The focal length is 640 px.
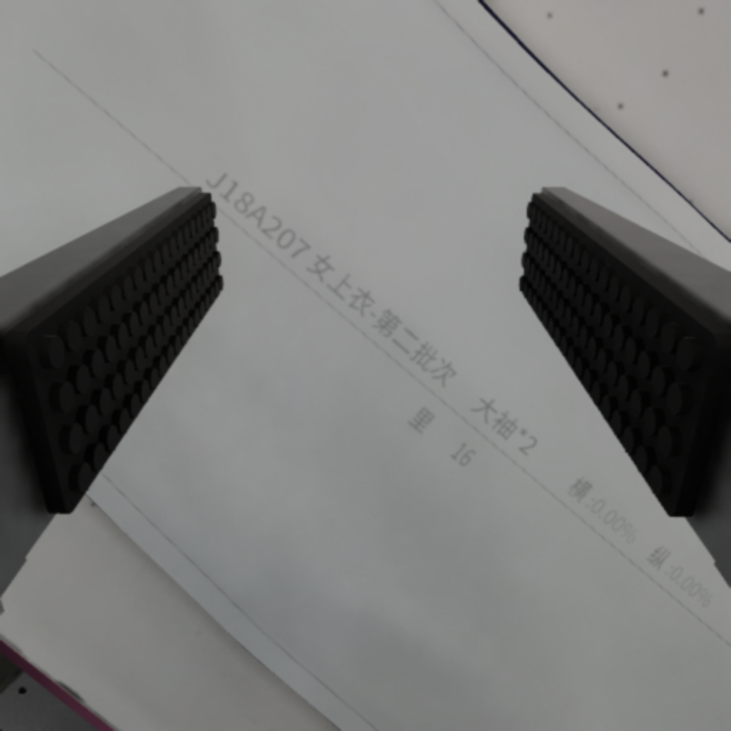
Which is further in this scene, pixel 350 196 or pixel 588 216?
pixel 350 196

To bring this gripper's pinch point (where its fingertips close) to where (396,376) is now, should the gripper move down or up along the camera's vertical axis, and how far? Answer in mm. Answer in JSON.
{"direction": "down", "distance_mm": 30}

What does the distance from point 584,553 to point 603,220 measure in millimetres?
192

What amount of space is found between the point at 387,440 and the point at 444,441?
22 mm

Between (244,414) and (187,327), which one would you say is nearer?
(187,327)

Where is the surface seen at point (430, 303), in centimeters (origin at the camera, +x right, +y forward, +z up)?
(2.4, 23.3, 2.3)

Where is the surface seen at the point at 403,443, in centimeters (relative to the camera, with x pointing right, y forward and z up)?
(1.4, 24.2, -2.9)

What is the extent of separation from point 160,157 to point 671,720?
302 millimetres

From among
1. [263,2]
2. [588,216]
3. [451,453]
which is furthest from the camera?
[451,453]

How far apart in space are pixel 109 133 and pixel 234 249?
0.056m

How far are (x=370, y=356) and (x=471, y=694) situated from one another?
5.78 inches

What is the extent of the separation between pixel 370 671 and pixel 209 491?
99 millimetres

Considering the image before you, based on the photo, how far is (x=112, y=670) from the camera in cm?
25.5

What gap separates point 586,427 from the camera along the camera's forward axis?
0.245m

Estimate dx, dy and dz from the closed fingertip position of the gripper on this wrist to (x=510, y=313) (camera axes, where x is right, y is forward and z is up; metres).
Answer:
(0.052, 0.105, -0.007)

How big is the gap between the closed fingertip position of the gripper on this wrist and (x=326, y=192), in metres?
0.101

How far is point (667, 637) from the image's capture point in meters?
0.263

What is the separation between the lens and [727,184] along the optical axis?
0.773 ft

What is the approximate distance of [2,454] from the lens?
57 millimetres

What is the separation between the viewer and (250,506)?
24.3 centimetres

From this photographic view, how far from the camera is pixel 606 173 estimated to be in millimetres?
229

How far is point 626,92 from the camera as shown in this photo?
228 millimetres

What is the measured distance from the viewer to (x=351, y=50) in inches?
8.53

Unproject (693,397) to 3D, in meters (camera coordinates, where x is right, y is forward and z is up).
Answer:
(0.031, 0.061, -0.003)

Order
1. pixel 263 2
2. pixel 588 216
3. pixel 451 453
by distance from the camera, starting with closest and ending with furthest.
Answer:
pixel 588 216, pixel 263 2, pixel 451 453

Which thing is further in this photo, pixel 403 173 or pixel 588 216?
pixel 403 173

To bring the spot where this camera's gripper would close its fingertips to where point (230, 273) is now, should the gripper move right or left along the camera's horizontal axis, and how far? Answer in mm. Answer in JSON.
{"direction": "left", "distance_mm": 49}
